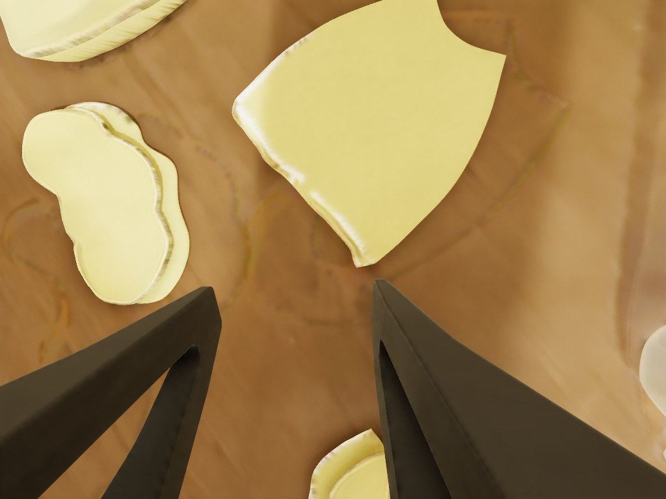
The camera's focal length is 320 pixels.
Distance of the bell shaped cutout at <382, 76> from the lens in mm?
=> 136 mm.
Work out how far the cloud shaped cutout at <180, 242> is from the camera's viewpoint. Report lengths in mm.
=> 144 mm.
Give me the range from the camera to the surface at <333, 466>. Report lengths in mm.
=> 129 mm.
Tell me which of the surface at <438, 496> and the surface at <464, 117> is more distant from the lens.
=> The surface at <464, 117>.
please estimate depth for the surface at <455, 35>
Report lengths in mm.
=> 134 mm.
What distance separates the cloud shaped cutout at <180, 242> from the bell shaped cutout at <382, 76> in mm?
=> 116 mm.
